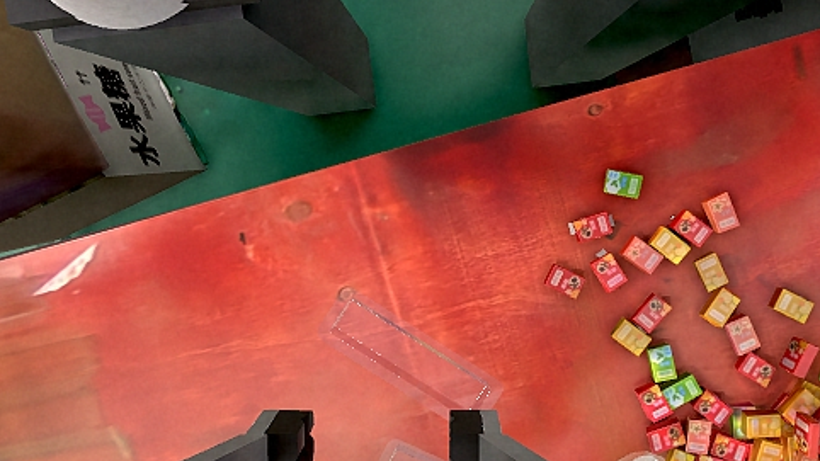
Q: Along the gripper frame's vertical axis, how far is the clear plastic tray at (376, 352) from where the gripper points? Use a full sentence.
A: The up/down move of the end effector in its own frame that lines it up with the clear plastic tray at (376, 352) is 5.7 centimetres down.
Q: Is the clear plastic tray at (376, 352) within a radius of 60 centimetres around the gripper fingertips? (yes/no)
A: yes
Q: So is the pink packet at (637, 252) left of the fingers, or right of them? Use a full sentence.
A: To line up with the pink packet at (637, 252), the gripper must shift right.
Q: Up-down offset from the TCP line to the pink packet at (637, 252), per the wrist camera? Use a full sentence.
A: Viewed through the wrist-mounted camera, the pink packet at (637, 252) is displaced vertically from the gripper's boresight by 1.9 centimetres up.
